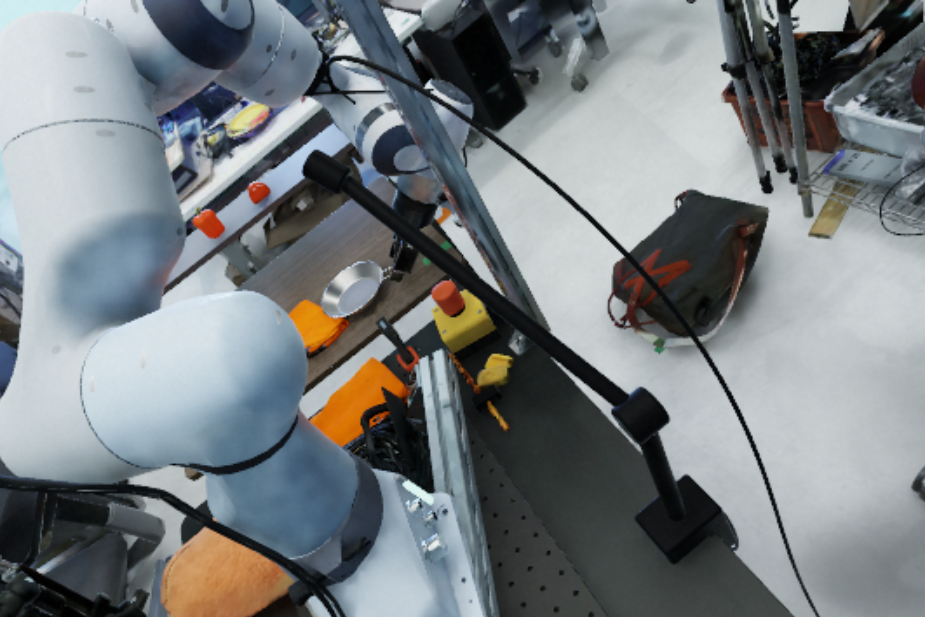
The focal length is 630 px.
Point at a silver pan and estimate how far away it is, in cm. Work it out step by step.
Pixel: (342, 302)
Endpoints: (327, 315), (377, 264)
Size in the image = √((377 - 327)² + (315 - 264)²) = 71 px
Physical size ≈ 13.5 cm
Depth = focal length · physical size / size in the image = 630 · 13.5 / 71 = 119.8 cm
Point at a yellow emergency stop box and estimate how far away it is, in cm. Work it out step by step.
Pixel: (459, 328)
Endpoints: (442, 280), (483, 348)
Size in the image = √((483 - 442)² + (348 - 280)²) = 79 px
Physical size ≈ 11.5 cm
Depth = focal length · physical size / size in the image = 630 · 11.5 / 79 = 91.7 cm
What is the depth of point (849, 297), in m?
1.506
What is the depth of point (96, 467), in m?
0.440
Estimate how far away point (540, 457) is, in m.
0.752
